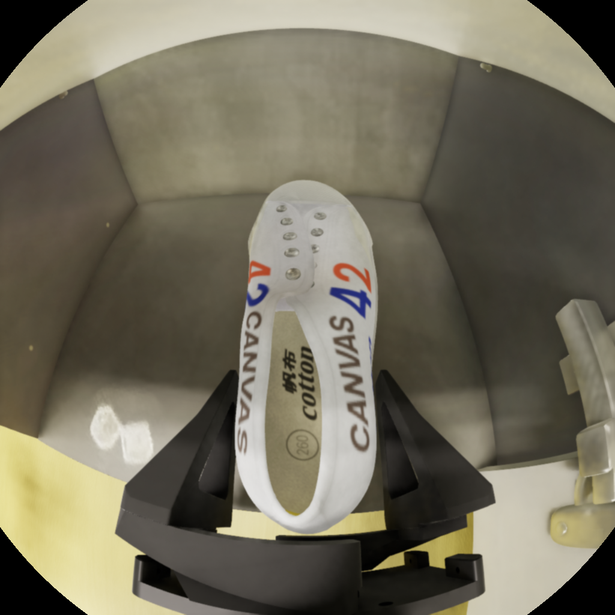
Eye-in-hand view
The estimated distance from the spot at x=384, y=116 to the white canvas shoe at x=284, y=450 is 287 mm.
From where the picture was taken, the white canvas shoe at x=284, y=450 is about 116 mm away.
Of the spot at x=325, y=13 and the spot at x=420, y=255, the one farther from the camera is the spot at x=420, y=255.
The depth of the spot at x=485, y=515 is 96 mm.
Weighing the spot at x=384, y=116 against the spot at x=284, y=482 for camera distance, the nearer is the spot at x=284, y=482.
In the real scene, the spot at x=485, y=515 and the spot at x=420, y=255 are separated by 223 mm, point to point.
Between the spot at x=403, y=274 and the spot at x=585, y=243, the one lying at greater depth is the spot at x=403, y=274.
